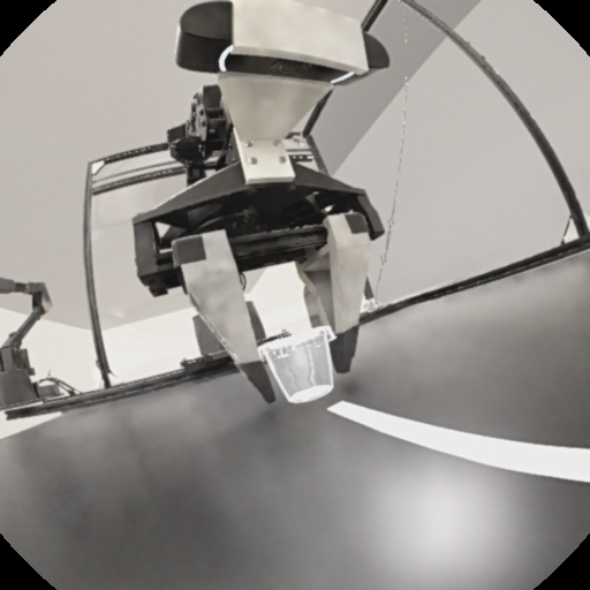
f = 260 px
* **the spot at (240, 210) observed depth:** 5.5 inches
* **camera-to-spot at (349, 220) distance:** 5.6 inches
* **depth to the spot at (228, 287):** 4.5 inches
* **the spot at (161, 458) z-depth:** 3.5 inches
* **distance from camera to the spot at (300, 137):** 31.5 inches
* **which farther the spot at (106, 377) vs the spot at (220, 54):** the spot at (106, 377)
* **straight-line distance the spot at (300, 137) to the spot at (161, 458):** 37.3 inches
